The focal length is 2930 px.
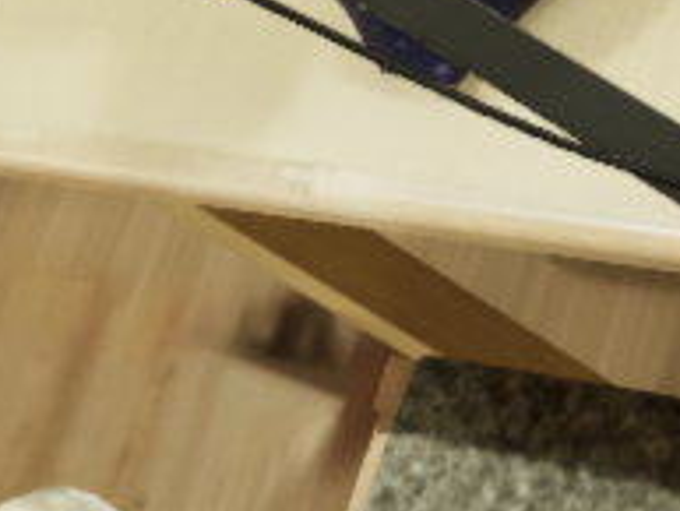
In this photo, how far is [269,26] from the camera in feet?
5.756

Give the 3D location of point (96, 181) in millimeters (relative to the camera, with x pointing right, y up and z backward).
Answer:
(-151, 46, -1816)

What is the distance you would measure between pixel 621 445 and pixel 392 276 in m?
0.308

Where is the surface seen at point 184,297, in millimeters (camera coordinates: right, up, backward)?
(-151, -41, -2866)

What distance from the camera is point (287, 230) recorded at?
2.071 meters

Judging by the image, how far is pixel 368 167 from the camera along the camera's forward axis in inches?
65.11

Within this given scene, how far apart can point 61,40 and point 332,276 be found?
0.327 metres

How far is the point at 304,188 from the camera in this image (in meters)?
1.680

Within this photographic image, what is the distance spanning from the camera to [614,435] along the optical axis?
1909 mm

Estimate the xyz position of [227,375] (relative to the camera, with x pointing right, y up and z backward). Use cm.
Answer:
(-10.7, -11.4, -278.6)

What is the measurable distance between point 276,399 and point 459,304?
552 mm

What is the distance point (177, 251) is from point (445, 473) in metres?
0.953

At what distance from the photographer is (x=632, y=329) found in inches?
98.31

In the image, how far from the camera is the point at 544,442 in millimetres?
1943

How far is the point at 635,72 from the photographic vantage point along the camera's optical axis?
155.4 cm

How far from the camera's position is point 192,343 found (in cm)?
283.4

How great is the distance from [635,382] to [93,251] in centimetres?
71.9
